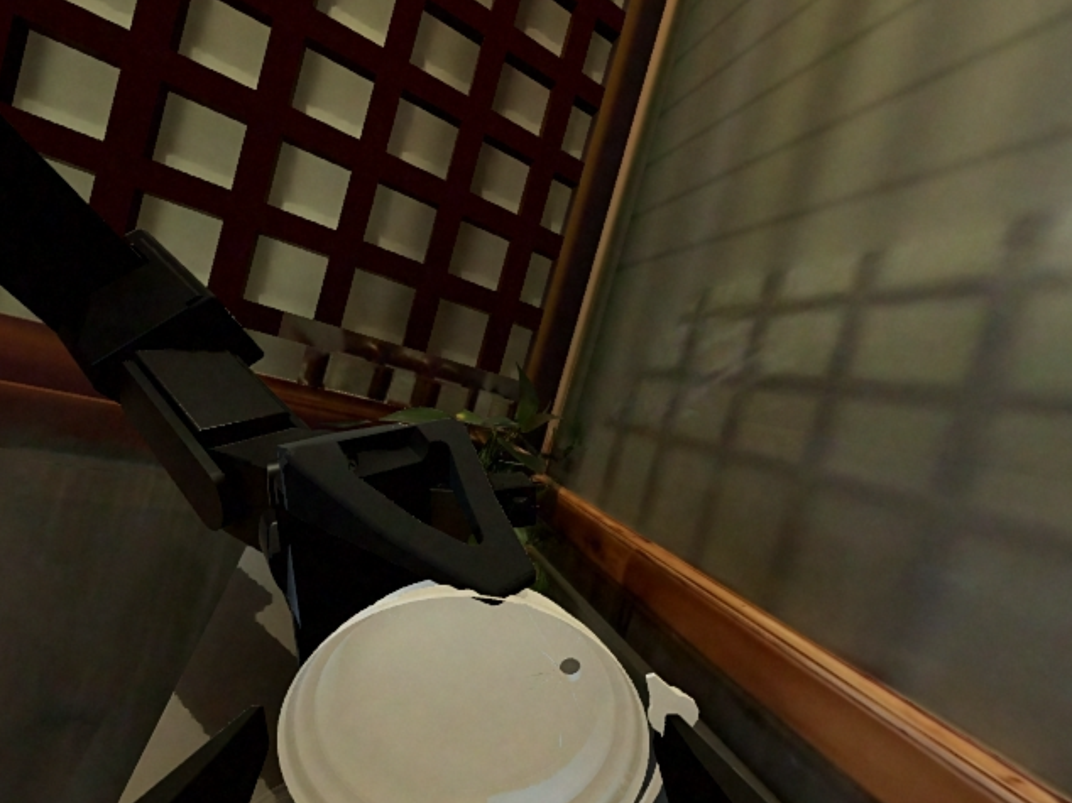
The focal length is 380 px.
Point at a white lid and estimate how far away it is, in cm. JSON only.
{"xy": [389, 729], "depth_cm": 11.5}
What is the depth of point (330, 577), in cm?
13.9
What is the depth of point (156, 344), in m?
0.289
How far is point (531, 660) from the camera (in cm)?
10.9
